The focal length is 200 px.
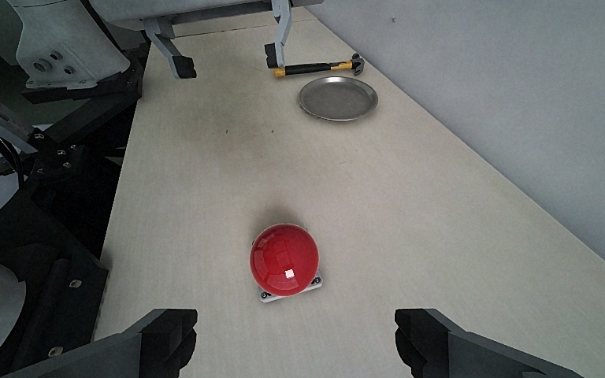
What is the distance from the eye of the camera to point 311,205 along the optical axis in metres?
0.351

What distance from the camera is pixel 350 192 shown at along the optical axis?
0.366 meters

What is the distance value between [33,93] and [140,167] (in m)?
0.351

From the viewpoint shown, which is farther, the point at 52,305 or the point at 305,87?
the point at 305,87

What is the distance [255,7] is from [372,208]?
0.304 metres

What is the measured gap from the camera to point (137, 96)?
1.788ft

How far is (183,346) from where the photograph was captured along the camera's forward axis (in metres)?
0.070

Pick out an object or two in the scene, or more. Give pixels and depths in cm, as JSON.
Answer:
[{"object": "red button", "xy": [271, 266], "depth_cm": 22.8}, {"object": "silver metal plate", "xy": [318, 98], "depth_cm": 54.3}]

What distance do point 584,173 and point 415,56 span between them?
385 millimetres

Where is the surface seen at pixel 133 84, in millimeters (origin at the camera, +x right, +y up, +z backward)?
(-457, 282, -545)

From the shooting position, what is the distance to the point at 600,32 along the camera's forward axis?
0.243 metres

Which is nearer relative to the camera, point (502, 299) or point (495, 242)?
point (502, 299)

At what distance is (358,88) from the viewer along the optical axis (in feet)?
1.843

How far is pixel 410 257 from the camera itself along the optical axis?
0.297m

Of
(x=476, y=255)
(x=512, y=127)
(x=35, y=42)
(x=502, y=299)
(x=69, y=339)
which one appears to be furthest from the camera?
(x=35, y=42)

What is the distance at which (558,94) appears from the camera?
288 mm

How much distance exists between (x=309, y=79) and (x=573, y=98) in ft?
1.706

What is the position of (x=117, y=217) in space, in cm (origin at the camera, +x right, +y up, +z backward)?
(-31.7, -4.9, -34.5)
